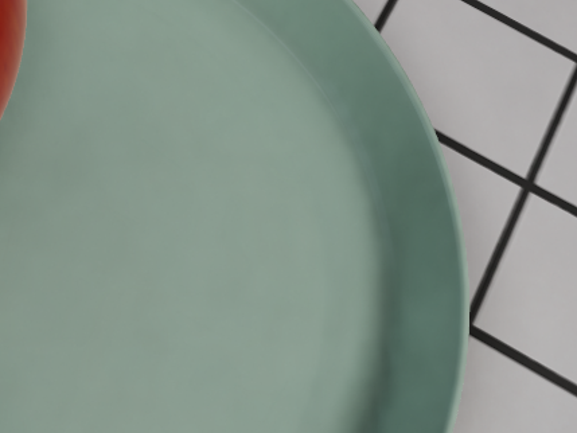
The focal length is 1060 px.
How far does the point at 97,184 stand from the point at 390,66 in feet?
0.218

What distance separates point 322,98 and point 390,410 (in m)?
0.070

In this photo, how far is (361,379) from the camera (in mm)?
215

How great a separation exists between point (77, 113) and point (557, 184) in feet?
0.372

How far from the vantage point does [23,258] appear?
0.683 feet

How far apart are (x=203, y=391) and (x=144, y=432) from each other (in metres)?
0.014

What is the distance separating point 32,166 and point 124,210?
2.1cm

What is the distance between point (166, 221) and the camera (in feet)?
0.718

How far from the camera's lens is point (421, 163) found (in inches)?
8.69

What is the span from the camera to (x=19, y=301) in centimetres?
20.5

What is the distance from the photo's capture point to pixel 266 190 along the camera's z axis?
0.227 meters

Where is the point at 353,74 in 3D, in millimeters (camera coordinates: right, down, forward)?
(14, -31, 231)

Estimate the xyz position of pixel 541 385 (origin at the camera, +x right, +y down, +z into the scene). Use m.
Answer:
(0.054, 0.036, 0.237)

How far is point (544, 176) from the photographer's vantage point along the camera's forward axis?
255 millimetres

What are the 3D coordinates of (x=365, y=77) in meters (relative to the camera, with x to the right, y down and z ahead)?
(0.016, -0.030, 0.229)

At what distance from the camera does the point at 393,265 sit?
22.4 centimetres

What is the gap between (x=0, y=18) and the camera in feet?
0.540
